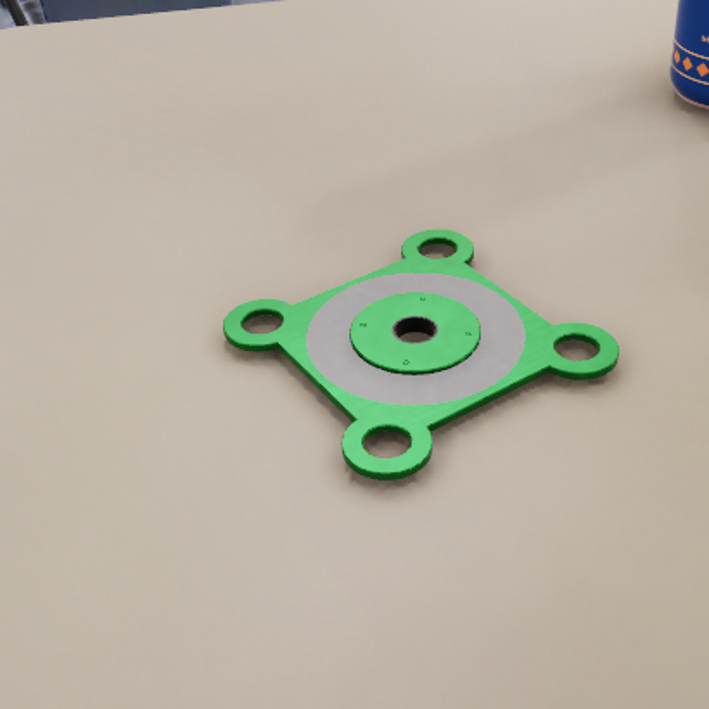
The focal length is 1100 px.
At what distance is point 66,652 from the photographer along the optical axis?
27.0 cm

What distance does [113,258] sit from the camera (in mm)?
408

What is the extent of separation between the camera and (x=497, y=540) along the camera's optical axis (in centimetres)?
29.1

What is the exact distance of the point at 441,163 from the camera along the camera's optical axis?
453mm

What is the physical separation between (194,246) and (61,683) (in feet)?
0.625

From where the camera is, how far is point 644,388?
0.335 meters

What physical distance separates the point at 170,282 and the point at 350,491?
0.411 ft

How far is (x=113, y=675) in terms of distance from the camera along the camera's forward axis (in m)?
0.264

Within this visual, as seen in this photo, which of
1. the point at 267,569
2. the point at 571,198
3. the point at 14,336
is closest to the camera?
the point at 267,569

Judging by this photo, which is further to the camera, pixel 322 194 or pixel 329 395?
pixel 322 194

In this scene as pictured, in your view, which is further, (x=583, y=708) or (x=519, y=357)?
(x=519, y=357)

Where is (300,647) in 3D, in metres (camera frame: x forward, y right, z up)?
(0.267, -0.013, -0.070)

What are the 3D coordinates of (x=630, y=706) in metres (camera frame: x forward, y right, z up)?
(0.250, 0.062, -0.079)

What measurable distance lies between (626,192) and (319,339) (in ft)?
0.490

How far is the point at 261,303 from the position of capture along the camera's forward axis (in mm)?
371

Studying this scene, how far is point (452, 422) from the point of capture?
327 mm

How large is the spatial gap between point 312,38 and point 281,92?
65 mm

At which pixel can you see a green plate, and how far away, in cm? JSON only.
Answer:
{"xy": [479, 334], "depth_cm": 34.9}
